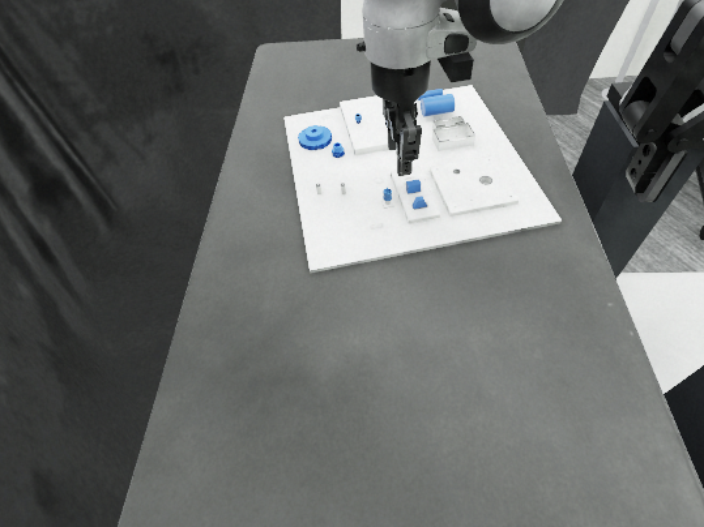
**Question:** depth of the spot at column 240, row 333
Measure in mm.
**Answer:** Around 579 mm.

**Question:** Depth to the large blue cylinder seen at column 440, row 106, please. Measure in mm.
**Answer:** Roughly 802 mm.

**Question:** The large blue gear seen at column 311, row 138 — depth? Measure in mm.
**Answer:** 784 mm from the camera.

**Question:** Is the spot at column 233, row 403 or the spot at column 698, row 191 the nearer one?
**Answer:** The closer one is the spot at column 233, row 403.

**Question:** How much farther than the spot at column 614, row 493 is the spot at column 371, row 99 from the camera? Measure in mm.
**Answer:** Approximately 414 mm.

